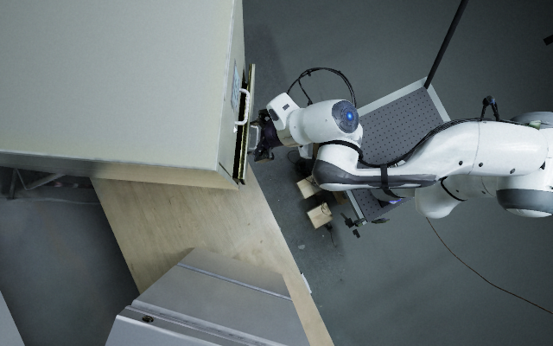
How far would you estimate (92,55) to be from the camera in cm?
39.2

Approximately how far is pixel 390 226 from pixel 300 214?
0.766m

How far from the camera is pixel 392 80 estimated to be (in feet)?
7.412

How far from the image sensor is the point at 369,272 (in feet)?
6.781

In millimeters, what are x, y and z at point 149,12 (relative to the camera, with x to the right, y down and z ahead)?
(-202, -254, 407)

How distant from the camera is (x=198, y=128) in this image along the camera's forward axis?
1.299ft

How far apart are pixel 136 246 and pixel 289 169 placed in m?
1.266

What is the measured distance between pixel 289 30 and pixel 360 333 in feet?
8.347

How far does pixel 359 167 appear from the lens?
1.204m

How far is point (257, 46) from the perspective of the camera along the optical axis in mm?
2167

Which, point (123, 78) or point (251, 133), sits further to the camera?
point (251, 133)

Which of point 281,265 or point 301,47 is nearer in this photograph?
point 281,265

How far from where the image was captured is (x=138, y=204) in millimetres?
1106

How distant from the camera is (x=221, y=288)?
2.343 ft

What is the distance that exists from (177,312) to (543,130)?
800 mm

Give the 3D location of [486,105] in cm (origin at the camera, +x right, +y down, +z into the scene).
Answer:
(56.2, -18.1, 68.7)

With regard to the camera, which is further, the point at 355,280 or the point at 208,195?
the point at 355,280

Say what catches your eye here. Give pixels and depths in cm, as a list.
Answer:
- paper note (234, 101): 54.5 cm
